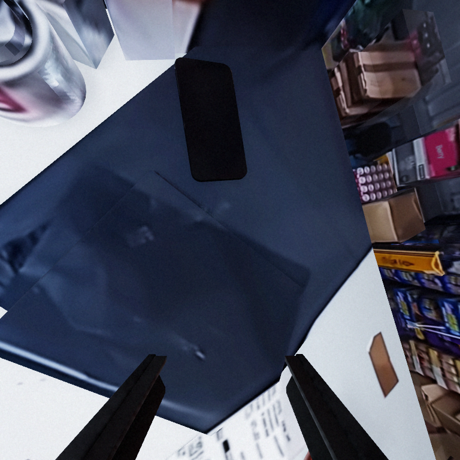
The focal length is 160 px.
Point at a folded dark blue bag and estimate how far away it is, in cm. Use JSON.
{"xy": [70, 323], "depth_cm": 15.9}
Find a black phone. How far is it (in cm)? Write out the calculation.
Location: (206, 95)
Edges: (201, 59), (220, 180)
Span in pixels = √((220 − 201)² + (180 − 59)²) = 122 px
Physical span ≈ 16.2 cm
Distance = focal length × physical span / span in pixels = 160 × 16.2 / 122 = 21.2 cm
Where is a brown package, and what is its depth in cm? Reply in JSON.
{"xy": [407, 76], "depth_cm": 88.0}
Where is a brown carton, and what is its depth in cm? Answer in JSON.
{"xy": [400, 220], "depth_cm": 104.8}
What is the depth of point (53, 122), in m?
0.17
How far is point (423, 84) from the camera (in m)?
0.84
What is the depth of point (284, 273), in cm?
23.8
